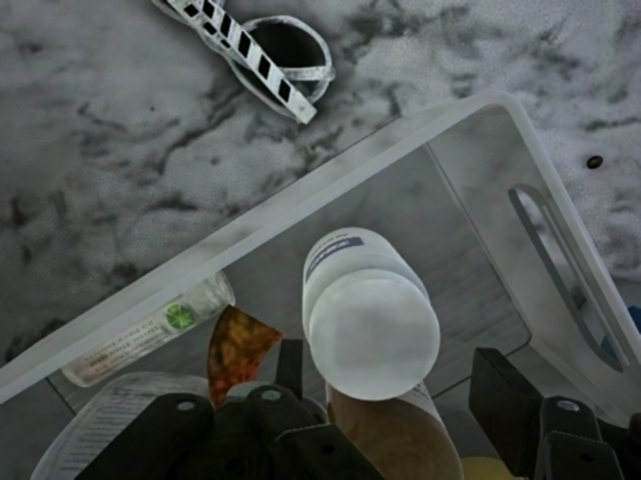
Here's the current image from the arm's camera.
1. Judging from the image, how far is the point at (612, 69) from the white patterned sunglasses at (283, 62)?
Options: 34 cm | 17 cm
17 cm
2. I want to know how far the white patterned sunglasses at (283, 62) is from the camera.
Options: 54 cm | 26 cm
26 cm
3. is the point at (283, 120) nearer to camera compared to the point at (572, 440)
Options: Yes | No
No
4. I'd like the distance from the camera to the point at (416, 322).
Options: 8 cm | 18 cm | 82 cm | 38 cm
18 cm
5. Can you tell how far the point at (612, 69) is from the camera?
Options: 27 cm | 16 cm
27 cm
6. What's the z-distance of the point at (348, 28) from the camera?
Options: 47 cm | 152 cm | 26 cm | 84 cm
26 cm
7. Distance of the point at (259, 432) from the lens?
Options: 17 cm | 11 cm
11 cm
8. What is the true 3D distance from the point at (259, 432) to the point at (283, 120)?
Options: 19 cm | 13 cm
19 cm
